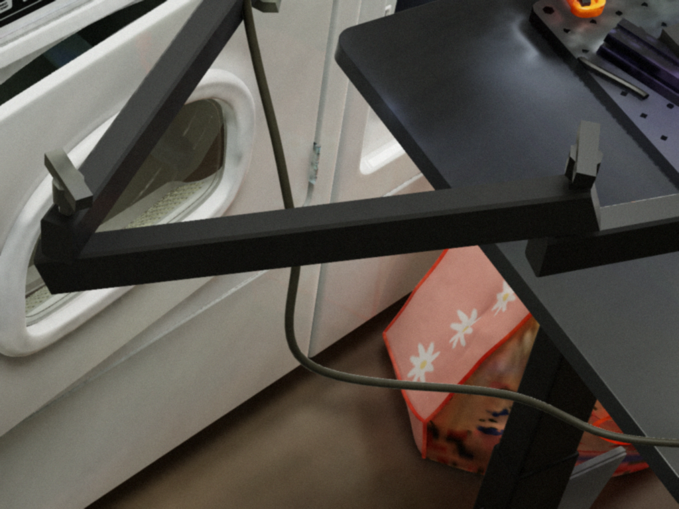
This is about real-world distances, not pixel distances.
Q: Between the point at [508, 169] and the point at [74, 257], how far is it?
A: The segment joining the point at [74, 257] and the point at [508, 169] has a length of 0.57 m.
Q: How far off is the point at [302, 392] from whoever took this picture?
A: Relative to the camera, the point at [302, 392] sits at a depth of 2.55 m.
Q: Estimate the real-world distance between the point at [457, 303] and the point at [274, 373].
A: The distance from the point at [457, 303] to the point at [274, 373] is 0.25 m.
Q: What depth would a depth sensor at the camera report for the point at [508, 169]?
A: The distance from the camera to the point at [508, 169] is 1.38 m.
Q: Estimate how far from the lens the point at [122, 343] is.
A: The point at [122, 343] has a depth from the camera of 2.04 m.
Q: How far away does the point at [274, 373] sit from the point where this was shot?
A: The point at [274, 373] has a depth from the camera of 2.43 m.
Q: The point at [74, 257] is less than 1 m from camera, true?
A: Yes
